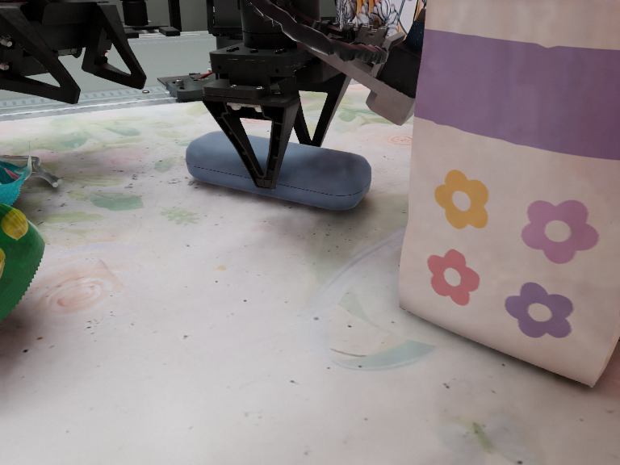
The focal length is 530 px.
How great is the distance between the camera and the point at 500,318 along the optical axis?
26.3 cm

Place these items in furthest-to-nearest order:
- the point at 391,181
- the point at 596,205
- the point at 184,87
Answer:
the point at 184,87 → the point at 391,181 → the point at 596,205

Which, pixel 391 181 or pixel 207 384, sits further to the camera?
pixel 391 181

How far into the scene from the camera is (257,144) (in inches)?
17.44

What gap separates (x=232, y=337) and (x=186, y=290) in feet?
0.18

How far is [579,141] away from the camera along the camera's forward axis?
207 mm

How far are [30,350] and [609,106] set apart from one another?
0.935 ft

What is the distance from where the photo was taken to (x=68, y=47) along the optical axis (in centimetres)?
48.9

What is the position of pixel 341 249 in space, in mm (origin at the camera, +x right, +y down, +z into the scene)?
(22, 11, 367)

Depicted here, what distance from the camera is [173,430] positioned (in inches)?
8.98

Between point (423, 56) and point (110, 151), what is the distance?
37.4cm

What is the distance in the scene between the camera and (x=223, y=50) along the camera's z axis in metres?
0.37

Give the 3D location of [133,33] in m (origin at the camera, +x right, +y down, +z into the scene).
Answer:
(-0.374, -0.422, 1.124)

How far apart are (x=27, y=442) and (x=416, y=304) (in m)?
0.20

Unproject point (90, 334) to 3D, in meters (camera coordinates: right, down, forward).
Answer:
(-0.116, 0.054, 0.282)

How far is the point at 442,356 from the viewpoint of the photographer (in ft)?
0.90

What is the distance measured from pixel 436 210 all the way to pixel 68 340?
20.2 cm

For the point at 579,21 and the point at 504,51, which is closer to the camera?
the point at 579,21

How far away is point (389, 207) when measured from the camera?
1.399ft

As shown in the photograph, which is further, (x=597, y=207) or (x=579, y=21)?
(x=597, y=207)

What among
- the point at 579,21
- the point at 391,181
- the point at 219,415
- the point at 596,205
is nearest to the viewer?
the point at 579,21

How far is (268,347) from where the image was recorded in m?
0.28

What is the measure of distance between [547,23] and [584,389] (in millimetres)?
170
